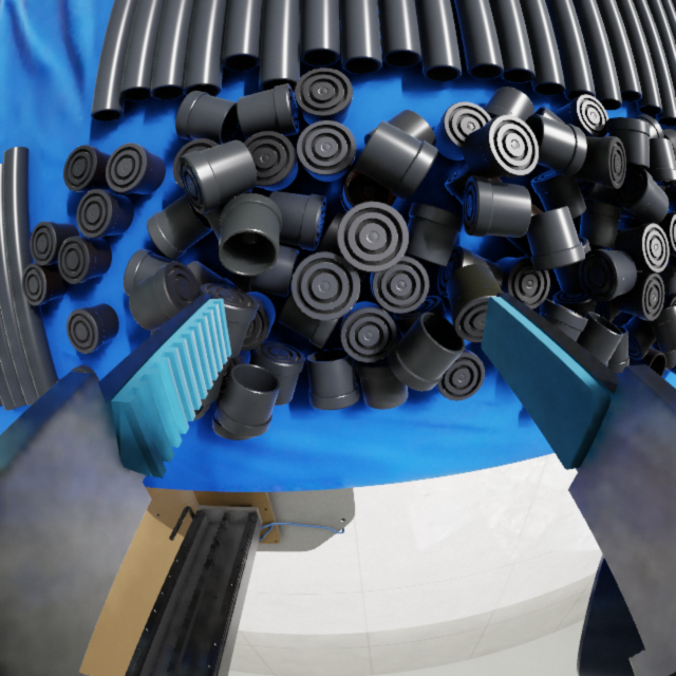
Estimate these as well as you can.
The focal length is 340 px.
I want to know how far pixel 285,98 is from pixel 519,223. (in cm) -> Roughly 14.1 centimetres.
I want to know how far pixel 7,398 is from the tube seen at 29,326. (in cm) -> Roughly 10.0 centimetres.
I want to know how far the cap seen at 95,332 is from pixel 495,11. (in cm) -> Roughly 36.0 centimetres.
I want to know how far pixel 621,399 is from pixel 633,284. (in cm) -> Roughly 19.5 centimetres.
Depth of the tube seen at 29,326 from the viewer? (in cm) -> Roughly 20.0 centimetres.
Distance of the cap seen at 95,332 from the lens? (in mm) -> Roughly 192 millimetres.
